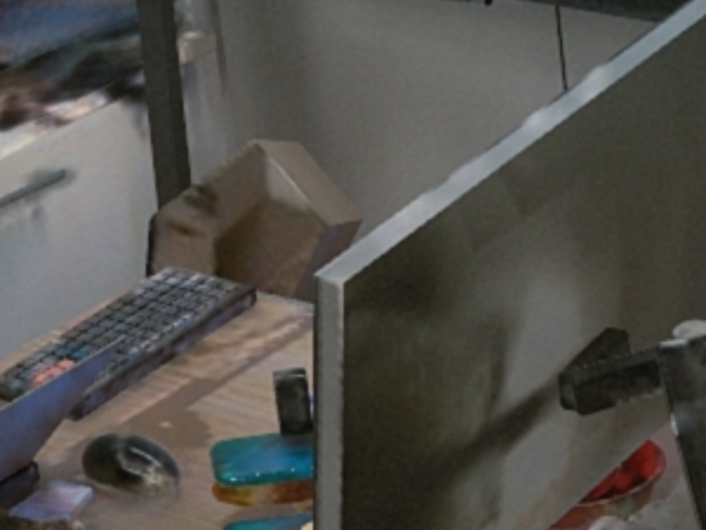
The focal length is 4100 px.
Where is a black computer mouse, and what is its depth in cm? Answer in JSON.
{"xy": [156, 465], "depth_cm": 377.1}
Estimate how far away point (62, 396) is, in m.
3.72
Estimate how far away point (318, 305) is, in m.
3.04
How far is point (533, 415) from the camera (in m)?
3.25
